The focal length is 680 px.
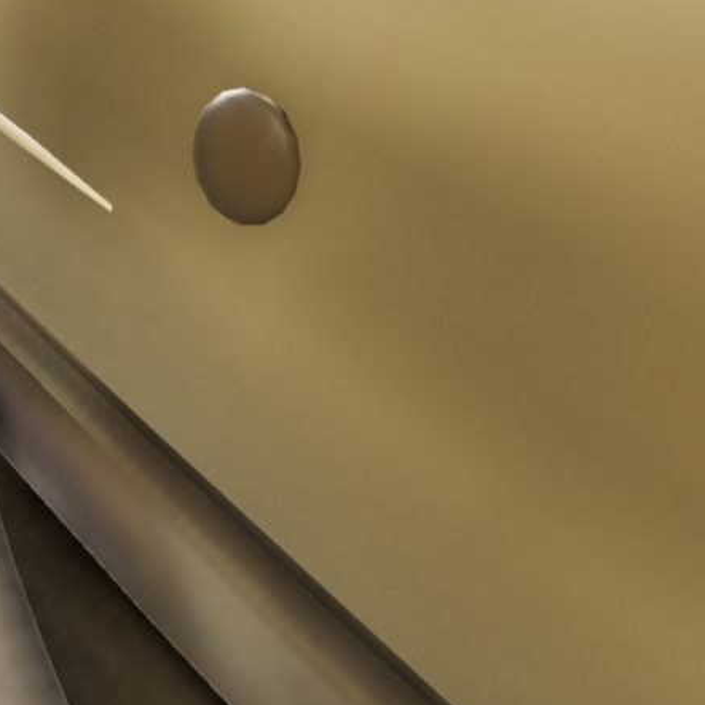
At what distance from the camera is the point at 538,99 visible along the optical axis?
3.0cm

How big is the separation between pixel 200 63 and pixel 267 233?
11mm

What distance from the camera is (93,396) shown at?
0.077m

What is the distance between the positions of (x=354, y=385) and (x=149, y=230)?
17mm

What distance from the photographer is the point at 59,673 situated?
2.91 inches

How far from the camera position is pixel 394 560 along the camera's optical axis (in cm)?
4.2

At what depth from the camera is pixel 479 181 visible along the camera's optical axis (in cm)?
3.2

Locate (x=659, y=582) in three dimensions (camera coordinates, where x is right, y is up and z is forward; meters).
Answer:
(0.014, -0.010, 0.035)

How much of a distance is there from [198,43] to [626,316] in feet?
0.088

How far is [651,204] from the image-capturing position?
0.029 meters

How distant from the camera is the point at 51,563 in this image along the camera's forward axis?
0.082 meters

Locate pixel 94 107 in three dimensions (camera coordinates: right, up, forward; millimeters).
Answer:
(-17, 16, 42)

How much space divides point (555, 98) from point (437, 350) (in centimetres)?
1.3

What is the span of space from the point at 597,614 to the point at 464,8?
0.030 m

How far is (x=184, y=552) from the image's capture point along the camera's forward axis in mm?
71

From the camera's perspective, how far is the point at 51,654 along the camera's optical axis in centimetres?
7.5

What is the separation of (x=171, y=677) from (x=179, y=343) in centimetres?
5.0

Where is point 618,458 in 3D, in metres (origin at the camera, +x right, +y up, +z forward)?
(0.012, -0.005, 0.034)
